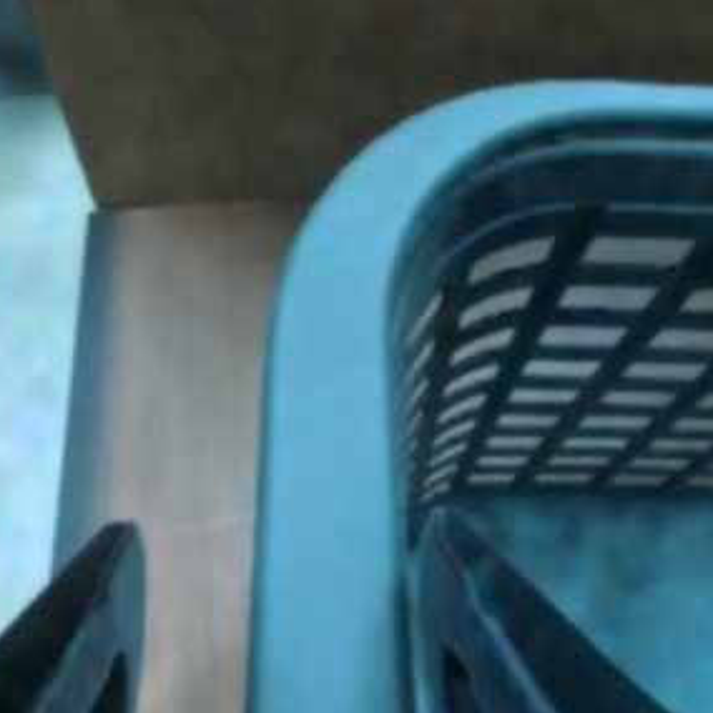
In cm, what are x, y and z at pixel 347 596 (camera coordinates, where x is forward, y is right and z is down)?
(10.5, -0.2, 3.1)

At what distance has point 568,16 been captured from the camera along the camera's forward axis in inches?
12.87

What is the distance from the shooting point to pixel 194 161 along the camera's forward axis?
1.386 ft

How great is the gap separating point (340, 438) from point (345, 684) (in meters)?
0.03

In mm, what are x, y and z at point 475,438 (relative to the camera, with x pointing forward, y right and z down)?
(295, 46, 28)

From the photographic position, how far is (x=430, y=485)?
1.072 ft

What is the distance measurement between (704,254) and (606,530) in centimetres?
21.9

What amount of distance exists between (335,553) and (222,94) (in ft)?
1.07

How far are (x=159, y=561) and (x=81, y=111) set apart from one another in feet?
0.84

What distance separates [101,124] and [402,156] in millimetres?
321

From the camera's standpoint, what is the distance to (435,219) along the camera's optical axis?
0.14m

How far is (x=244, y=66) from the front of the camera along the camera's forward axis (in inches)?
13.80

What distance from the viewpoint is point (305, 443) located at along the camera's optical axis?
112mm

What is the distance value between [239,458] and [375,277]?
0.29 m

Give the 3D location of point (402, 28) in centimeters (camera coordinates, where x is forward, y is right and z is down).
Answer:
(33.1, 2.4, -17.3)

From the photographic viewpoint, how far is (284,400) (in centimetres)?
11.5

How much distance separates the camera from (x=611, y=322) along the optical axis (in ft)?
0.71

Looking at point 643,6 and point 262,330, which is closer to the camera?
point 643,6

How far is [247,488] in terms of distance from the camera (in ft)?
1.28
